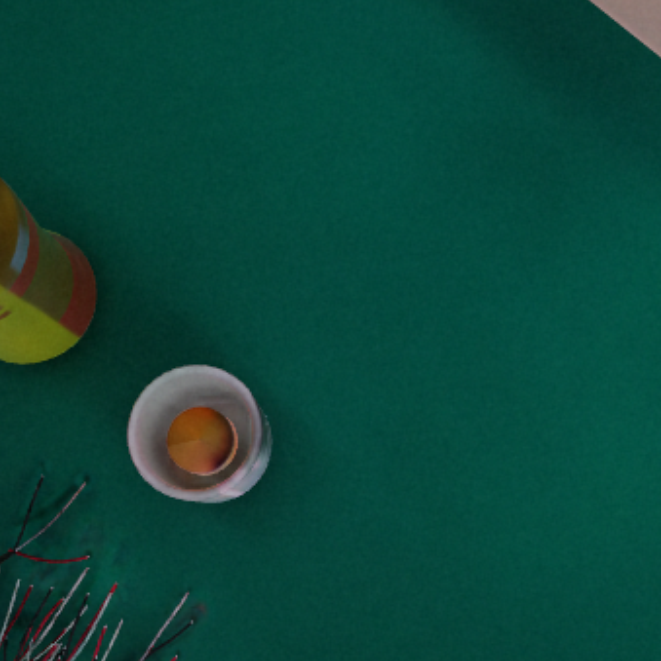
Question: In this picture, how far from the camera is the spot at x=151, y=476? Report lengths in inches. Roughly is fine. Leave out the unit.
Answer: 22

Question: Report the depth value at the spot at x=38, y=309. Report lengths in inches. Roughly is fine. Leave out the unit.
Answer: 22

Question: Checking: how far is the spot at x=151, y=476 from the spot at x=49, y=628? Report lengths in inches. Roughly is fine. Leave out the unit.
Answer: 4

